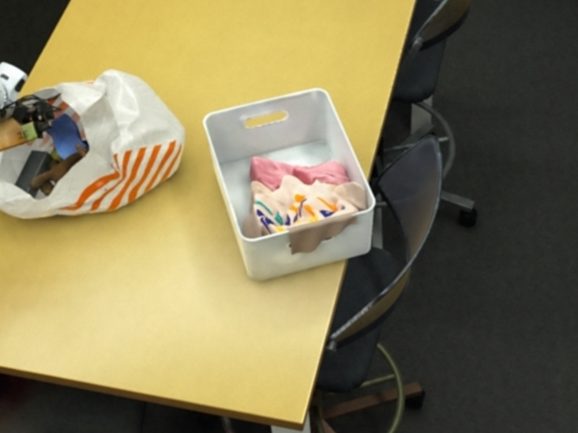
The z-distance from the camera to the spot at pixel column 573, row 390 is 3.42 m.
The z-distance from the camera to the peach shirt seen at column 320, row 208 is 2.43 m.
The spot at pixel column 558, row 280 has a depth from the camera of 3.68 m.
